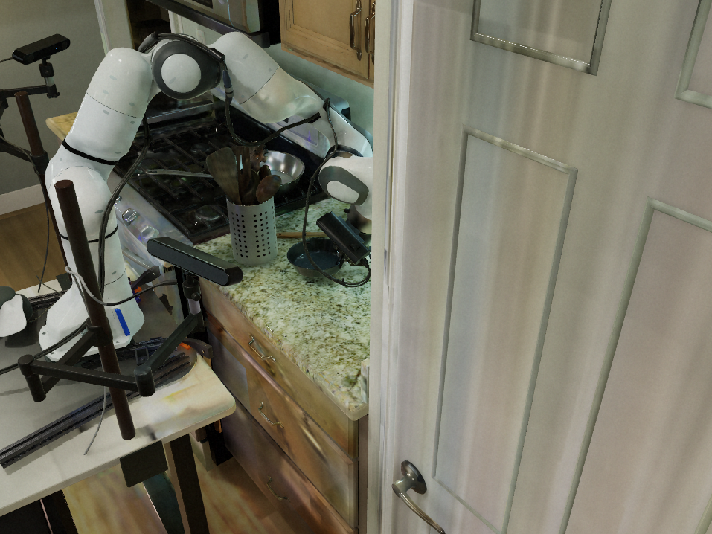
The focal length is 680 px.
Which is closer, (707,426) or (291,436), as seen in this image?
(707,426)

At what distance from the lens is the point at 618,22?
2.084ft

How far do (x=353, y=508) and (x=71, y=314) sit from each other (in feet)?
2.52

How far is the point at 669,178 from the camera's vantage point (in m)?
0.65

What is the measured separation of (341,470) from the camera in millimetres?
1561

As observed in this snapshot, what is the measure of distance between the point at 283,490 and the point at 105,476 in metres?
0.77

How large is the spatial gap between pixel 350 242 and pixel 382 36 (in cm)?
60.8

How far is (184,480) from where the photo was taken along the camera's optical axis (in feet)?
5.44

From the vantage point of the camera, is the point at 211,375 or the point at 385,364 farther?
the point at 211,375

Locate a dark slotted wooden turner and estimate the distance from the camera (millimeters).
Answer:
(242, 149), 1698 millimeters

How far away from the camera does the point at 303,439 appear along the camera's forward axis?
1.68 meters

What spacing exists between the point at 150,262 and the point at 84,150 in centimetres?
61.6

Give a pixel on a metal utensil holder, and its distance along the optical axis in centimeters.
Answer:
(269, 225), 174.8 centimeters

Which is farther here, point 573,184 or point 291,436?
point 291,436

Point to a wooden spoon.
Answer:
(266,187)

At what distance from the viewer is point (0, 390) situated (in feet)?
4.68

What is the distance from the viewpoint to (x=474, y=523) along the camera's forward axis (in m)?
1.14

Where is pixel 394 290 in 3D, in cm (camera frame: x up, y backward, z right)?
(-3.9, -113.2, 6.4)

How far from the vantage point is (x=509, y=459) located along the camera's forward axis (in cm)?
100.1

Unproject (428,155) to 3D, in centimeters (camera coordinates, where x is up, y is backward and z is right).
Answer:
(14.6, -90.0, 9.5)
